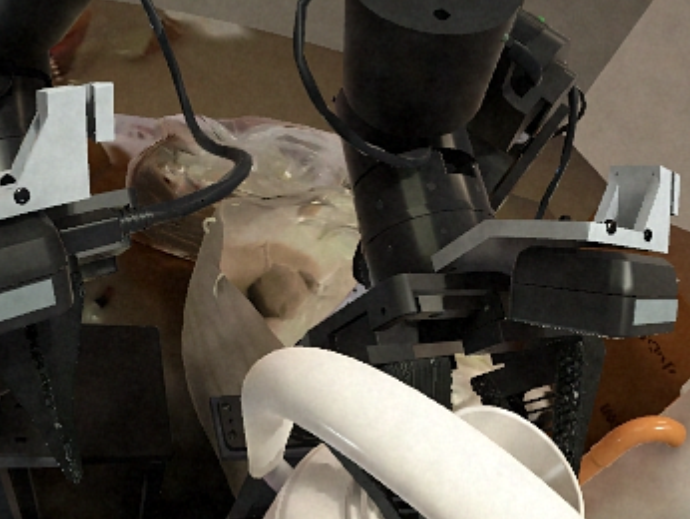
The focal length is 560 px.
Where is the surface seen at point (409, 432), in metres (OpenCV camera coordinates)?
(0.013, 0.035, 0.109)

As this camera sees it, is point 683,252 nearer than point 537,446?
No

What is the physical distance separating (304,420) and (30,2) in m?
0.15

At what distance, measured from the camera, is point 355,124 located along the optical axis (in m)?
0.24

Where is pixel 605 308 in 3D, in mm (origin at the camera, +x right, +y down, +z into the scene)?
(66, 11, 131)

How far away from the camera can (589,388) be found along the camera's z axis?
21.2 centimetres

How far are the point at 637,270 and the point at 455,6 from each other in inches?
3.71

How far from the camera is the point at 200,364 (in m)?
1.13

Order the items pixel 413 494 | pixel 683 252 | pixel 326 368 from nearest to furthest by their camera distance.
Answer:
pixel 413 494
pixel 326 368
pixel 683 252

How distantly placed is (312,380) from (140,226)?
6.9 centimetres

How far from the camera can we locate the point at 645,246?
0.504 ft

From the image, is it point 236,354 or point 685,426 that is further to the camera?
point 236,354

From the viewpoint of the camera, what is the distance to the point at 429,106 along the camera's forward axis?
0.614 feet

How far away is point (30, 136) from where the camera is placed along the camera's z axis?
13.4cm

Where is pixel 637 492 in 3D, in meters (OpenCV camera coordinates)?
(0.292, 0.229, 0.470)

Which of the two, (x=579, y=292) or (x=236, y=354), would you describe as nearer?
(x=579, y=292)

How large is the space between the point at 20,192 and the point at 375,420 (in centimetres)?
10.1

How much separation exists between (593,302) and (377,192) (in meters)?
0.11

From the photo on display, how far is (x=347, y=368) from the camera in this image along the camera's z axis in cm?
12.9

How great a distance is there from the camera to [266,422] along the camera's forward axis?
17.8 cm

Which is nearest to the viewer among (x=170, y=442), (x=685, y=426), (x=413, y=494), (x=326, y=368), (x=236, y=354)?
(x=413, y=494)

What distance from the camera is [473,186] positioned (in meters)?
0.22

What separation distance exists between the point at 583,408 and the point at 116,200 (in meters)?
0.20
